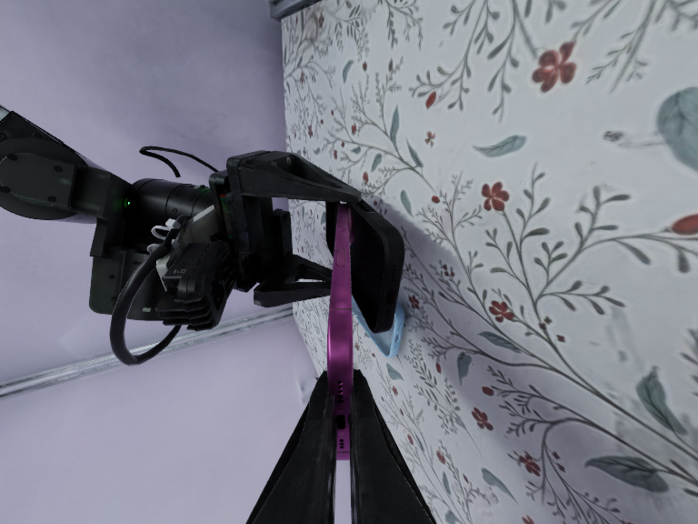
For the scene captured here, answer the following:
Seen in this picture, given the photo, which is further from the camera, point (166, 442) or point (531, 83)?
point (166, 442)

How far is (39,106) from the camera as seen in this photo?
0.402 meters

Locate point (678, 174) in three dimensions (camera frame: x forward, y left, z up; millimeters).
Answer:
(94, -121, 32)

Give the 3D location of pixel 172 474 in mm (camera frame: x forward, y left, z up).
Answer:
(513, 354, -425)

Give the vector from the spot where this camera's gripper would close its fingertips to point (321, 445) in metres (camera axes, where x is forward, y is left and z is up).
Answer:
(-0.035, 0.004, 0.001)

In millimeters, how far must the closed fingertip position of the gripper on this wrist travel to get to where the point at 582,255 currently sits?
128

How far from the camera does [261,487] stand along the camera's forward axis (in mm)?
510

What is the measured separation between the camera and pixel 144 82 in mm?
440

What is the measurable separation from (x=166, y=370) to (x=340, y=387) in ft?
2.669

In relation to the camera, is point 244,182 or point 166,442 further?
point 166,442

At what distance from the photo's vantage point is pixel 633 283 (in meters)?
0.110

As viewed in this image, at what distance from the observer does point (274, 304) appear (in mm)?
224

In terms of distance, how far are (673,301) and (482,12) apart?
170 mm

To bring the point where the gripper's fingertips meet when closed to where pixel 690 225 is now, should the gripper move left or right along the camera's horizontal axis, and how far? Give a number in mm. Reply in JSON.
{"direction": "right", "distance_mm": 127}

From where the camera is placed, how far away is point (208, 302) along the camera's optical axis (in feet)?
0.447

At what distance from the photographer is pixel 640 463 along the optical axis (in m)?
0.119

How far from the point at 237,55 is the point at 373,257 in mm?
530

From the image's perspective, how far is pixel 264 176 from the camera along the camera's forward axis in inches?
6.59

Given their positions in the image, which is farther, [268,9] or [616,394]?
[268,9]

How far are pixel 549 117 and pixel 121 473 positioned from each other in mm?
827

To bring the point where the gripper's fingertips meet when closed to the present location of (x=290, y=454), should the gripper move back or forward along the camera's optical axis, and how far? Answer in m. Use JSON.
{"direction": "back", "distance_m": 0.036}

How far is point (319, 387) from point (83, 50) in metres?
0.621

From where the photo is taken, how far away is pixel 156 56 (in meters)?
0.430

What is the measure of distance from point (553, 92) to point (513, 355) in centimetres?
14.8

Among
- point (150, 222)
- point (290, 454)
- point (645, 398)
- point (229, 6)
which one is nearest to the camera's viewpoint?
point (290, 454)

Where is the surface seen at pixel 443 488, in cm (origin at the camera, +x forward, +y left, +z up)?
(26.3, -9.8, -23.3)

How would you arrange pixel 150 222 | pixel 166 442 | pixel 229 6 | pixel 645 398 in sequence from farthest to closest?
pixel 166 442
pixel 229 6
pixel 150 222
pixel 645 398
